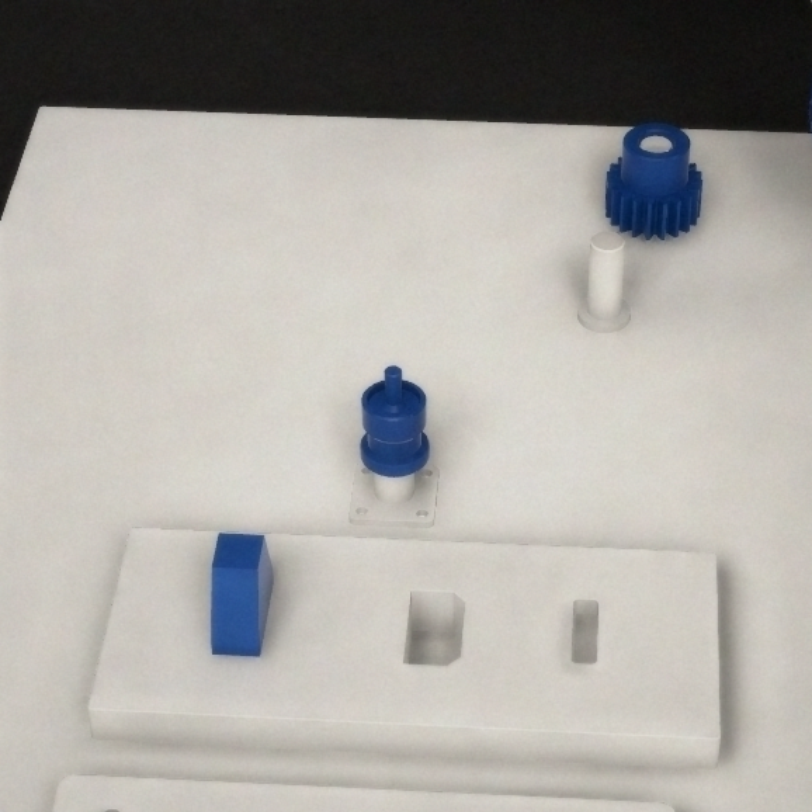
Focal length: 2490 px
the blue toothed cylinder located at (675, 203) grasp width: 2.2cm
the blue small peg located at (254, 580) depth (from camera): 46.2cm
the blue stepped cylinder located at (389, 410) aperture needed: 1.3cm
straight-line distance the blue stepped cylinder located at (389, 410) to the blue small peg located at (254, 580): 5.3cm
